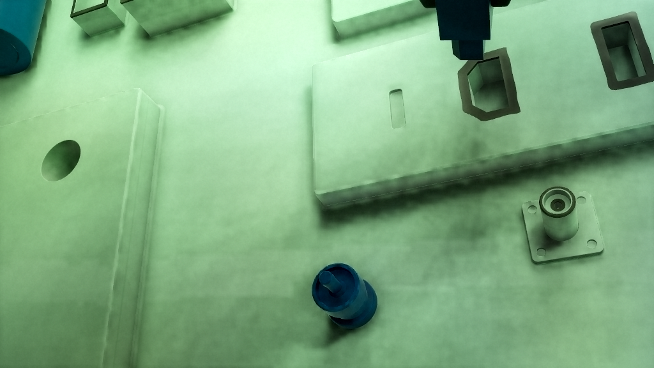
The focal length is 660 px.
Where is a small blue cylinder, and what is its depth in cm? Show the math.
Pixel: (338, 289)
Endpoints: (320, 271), (369, 320)
Apparent size = sqrt((369 - 320)**2 + (320 - 271)**2) = 69 px
Real size ~ 1.9 cm
Distance = focal length * real size / apparent size = 660 * 1.9 / 69 = 18.2 cm
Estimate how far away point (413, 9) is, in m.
0.22
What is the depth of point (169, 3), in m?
0.26
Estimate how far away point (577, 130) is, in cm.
17.3
